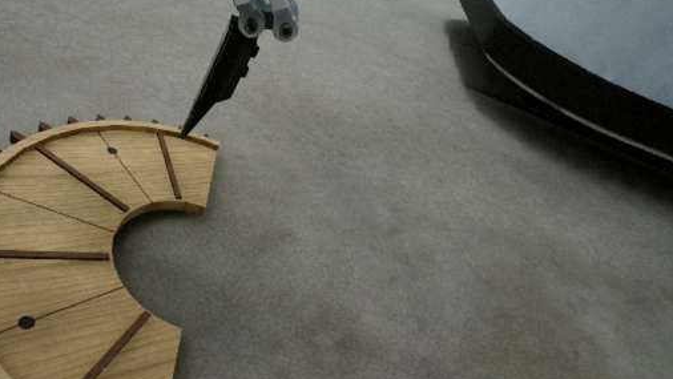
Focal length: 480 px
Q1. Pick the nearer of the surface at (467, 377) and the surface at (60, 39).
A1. That's the surface at (467, 377).

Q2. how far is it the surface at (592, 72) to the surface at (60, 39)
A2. Approximately 562 mm.

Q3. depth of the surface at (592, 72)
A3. Its depth is about 592 mm.

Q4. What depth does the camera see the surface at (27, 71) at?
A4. Depth: 358 mm.

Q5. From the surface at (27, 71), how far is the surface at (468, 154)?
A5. The distance is about 442 mm.

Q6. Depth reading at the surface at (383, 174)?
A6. Estimated at 451 mm.

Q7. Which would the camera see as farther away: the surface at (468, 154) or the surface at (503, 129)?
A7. I'd go with the surface at (503, 129).

